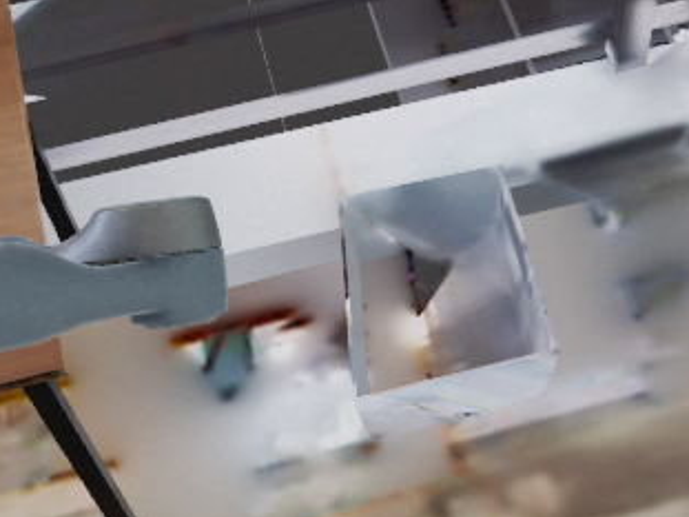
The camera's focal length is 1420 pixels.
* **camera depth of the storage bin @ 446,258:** 246 cm
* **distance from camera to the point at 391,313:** 241 cm
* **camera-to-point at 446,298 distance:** 242 cm
